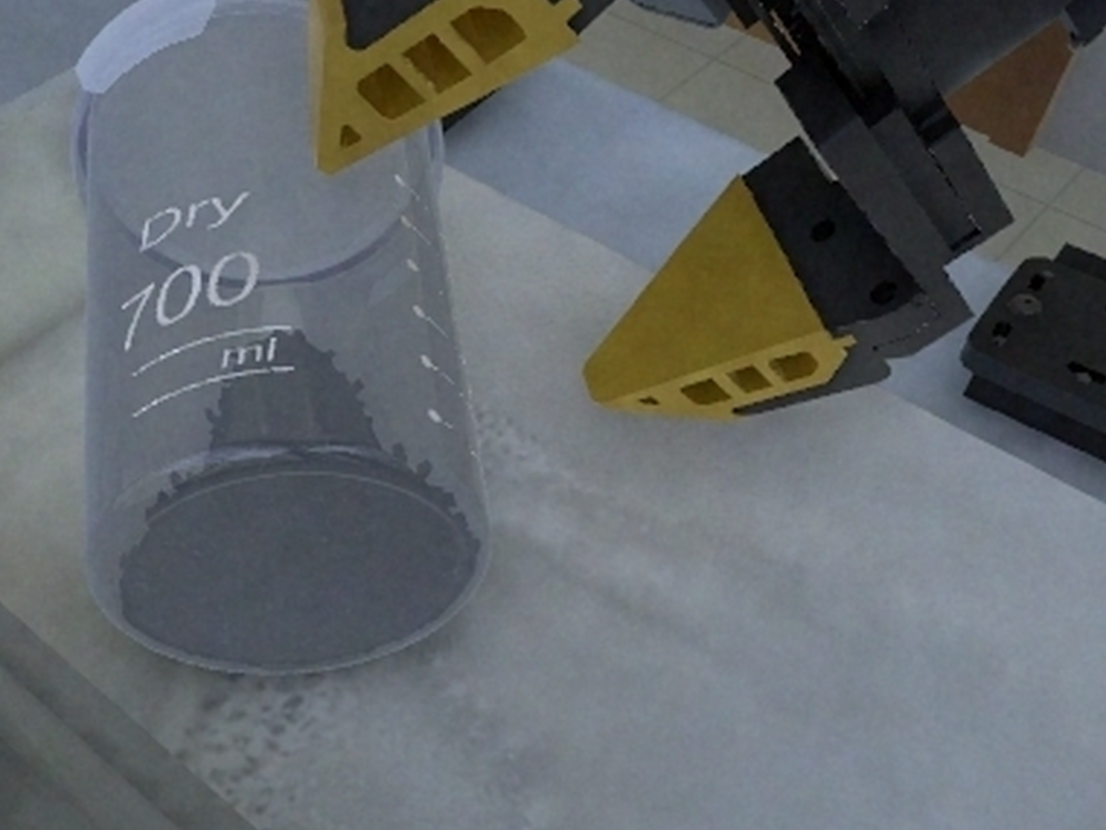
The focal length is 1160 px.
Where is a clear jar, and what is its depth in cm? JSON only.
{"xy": [283, 397], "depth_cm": 21.4}
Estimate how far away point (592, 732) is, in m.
0.27
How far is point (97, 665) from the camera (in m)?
0.28
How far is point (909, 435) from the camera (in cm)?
31.6
